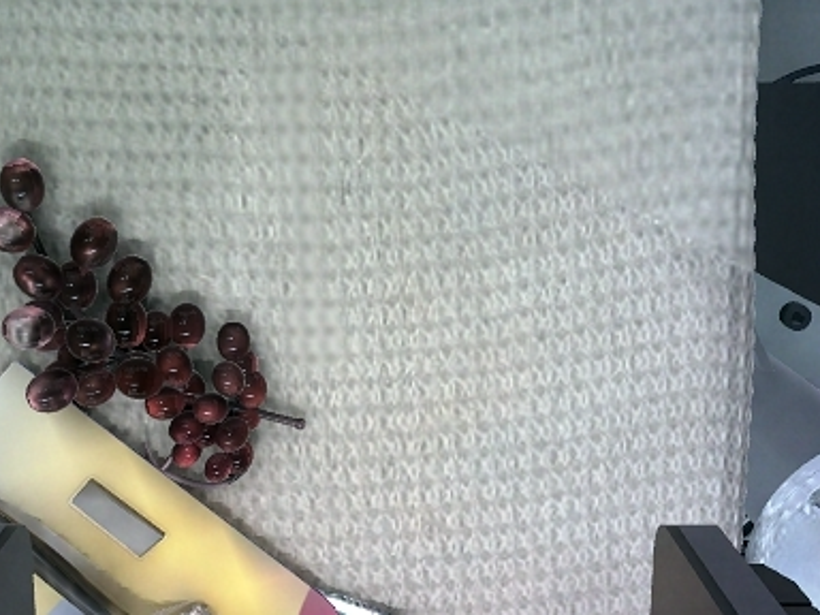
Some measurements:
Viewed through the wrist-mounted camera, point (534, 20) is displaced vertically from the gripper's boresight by 8.3 cm up.
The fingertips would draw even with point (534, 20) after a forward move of 30.5 cm.
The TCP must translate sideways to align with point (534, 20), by 6.7 cm right.
